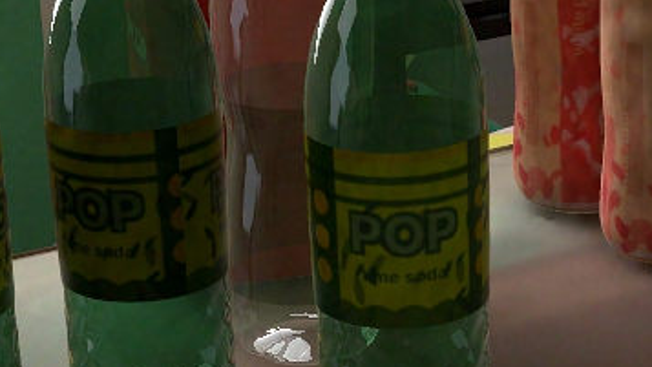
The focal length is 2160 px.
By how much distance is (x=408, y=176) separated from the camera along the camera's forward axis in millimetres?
747

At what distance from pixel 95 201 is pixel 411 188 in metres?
0.12

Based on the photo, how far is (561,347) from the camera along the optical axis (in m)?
0.88

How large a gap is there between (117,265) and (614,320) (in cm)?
22.9

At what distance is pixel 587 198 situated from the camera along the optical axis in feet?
3.33

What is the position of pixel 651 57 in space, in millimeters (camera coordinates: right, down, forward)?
(139, -54, 922)

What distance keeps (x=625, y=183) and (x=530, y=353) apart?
110 millimetres

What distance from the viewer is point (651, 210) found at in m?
0.95

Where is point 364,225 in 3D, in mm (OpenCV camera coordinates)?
(13, 15, 756)

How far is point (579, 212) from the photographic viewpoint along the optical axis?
1.02 metres

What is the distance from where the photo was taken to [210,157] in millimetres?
799

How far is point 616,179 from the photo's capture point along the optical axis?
95.6cm

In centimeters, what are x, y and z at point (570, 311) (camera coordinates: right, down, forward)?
(10.4, 5.5, 91.9)

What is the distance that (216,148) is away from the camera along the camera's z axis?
2.631ft

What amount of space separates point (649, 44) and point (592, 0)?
0.07 metres

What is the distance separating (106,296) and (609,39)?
0.27m

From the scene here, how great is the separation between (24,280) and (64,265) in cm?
16.9

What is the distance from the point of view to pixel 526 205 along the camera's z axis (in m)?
1.04
